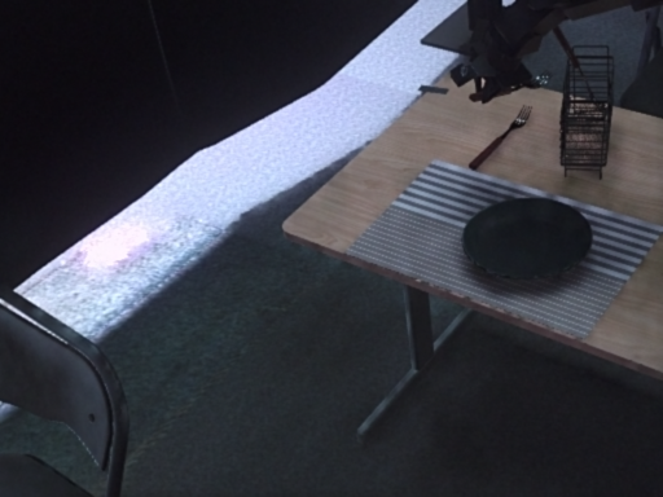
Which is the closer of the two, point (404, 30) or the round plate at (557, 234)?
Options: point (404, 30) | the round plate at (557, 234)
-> the round plate at (557, 234)
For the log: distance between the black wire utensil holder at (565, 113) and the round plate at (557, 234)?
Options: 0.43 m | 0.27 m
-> 0.27 m
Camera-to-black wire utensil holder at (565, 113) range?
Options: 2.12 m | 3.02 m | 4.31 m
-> 2.12 m
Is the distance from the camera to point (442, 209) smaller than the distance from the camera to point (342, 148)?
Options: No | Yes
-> Yes
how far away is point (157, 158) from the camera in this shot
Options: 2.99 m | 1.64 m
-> 2.99 m
